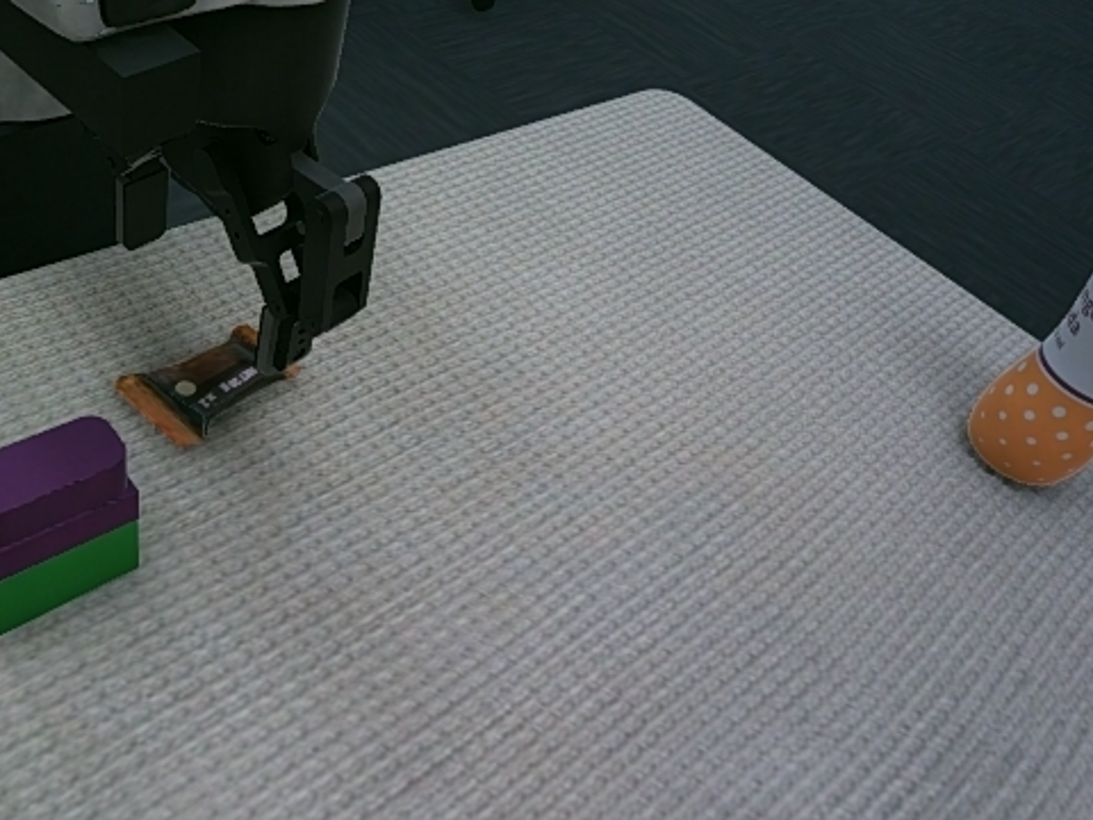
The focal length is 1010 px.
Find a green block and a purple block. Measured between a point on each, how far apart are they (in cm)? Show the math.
Green block: pixel (23, 607), depth ≈ 40.6 cm
Purple block: pixel (69, 493), depth ≈ 37.6 cm
Difference in the image plane ≈ 5.6 cm
Depth difference = 40.6 - 37.6 = 3.0 cm
Total distance = √(difference in the image plane² + depth difference²) = √(5.6² + 3.0²) = 6.4 cm
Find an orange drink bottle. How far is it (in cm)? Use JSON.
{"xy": [1028, 415], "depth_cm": 56.0}
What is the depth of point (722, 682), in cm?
46.1
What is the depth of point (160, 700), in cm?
40.4
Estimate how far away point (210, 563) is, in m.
0.45
